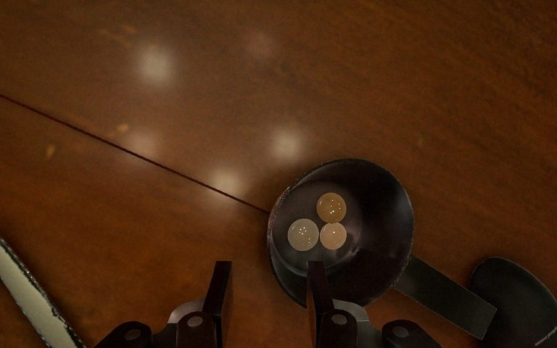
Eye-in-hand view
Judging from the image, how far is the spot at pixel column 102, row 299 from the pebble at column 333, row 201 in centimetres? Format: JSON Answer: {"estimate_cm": 14.8}
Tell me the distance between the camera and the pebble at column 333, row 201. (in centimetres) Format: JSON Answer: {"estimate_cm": 25.5}
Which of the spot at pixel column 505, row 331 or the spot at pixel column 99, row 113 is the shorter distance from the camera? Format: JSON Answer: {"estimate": "spot at pixel column 99, row 113"}
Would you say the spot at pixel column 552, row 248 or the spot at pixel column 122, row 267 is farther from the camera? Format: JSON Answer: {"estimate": "spot at pixel column 552, row 248"}
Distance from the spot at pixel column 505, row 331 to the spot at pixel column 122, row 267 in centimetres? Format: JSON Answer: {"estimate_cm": 25.1}
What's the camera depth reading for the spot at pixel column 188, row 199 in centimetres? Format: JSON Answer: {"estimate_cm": 24.3}
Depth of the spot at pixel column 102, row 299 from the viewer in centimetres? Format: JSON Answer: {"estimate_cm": 23.1}
